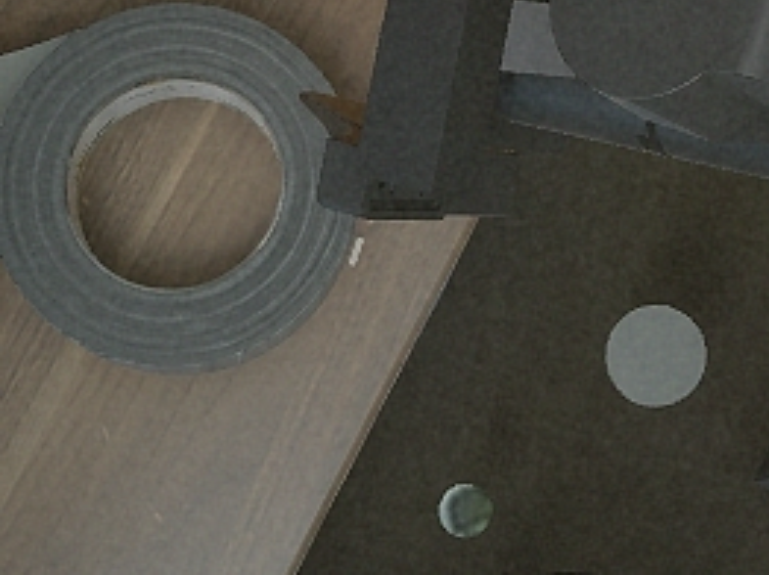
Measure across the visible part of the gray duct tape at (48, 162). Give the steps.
Actual span ≈ 13.8 cm
Opposite edges: (179, 3), (179, 374)
Span in pixels = 374 − 3 = 371 px
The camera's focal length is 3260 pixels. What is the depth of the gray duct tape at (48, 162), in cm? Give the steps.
Distance from the camera = focal length × actual span / span in pixels = 3260 × 13.8 / 371 = 121.3 cm
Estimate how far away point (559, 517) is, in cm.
211.2
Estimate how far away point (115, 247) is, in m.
1.25
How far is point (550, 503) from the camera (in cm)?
211.3
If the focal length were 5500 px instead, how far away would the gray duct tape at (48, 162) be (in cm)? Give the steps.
Distance from the camera = focal length × actual span / span in pixels = 5500 × 13.8 / 371 = 204.6 cm
